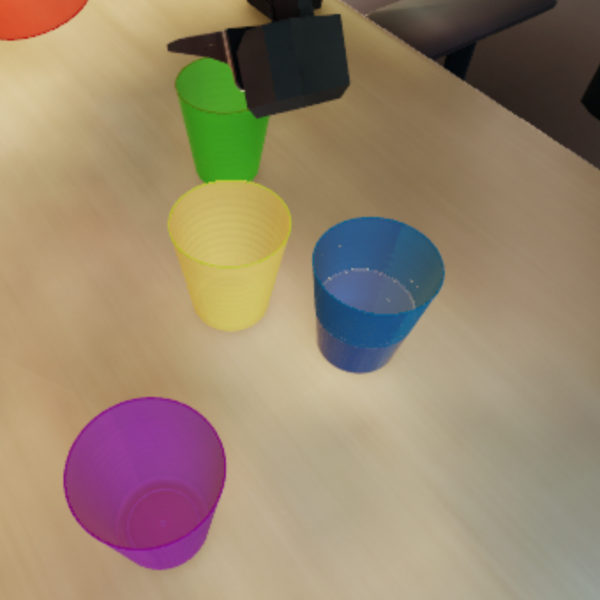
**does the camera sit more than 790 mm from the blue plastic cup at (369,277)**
No.

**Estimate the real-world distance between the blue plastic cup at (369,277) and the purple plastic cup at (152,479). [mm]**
191 mm.

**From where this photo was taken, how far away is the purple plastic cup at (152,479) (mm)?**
347 mm.

